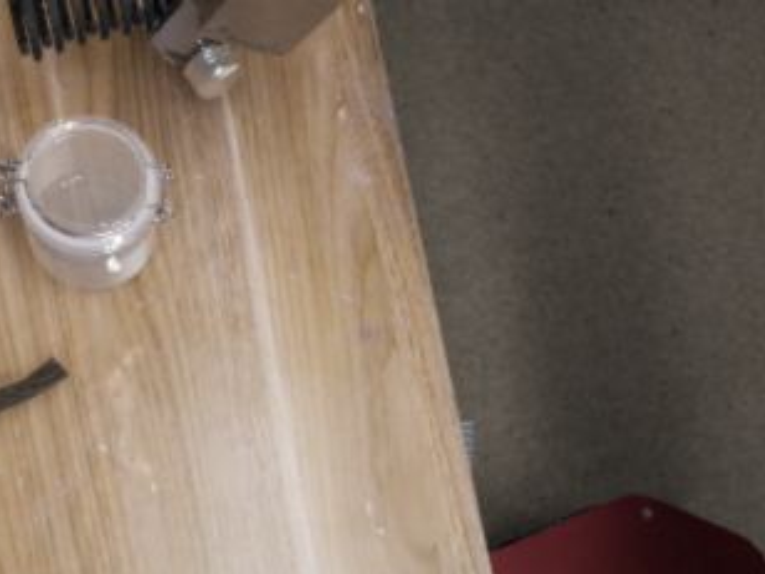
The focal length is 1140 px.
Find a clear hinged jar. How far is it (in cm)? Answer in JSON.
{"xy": [115, 180], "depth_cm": 63.0}
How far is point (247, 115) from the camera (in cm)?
74.2
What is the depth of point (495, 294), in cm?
168.1
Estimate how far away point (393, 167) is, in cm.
75.0
